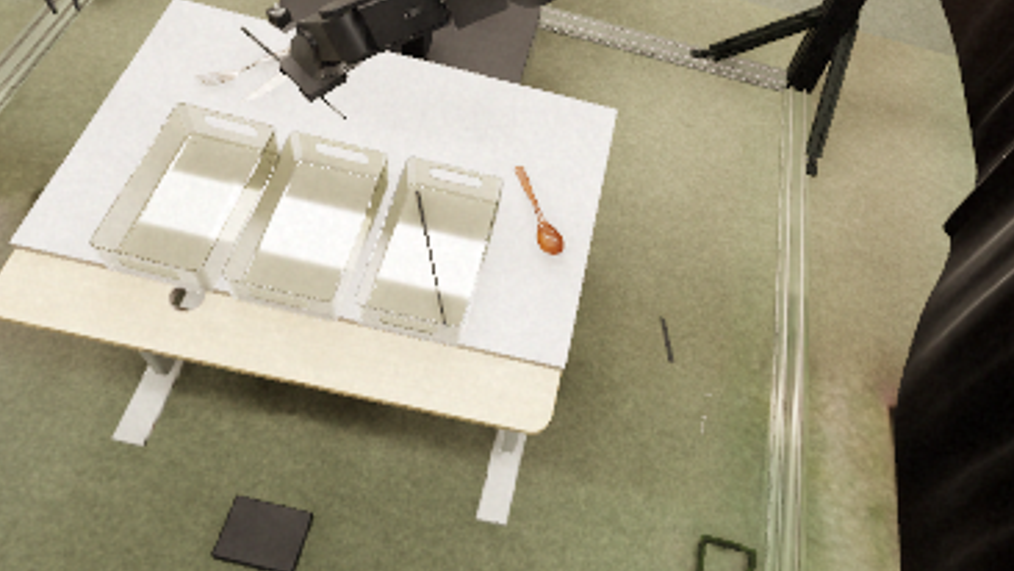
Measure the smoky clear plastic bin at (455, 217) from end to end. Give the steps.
Physical size ≈ 27.0 cm
Edge pixels: (404, 335), (451, 166)
Size in the image = √((451 - 404)² + (335 - 166)²) = 175 px
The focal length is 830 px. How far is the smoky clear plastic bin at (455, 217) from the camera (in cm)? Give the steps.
Depth = focal length · physical size / size in the image = 830 · 27.0 / 175 = 128.1 cm
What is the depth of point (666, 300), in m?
2.022
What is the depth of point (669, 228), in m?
2.141
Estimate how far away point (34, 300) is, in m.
1.140
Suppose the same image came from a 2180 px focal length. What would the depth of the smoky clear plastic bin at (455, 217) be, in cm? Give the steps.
Depth = focal length · physical size / size in the image = 2180 · 27.0 / 175 = 336.3 cm
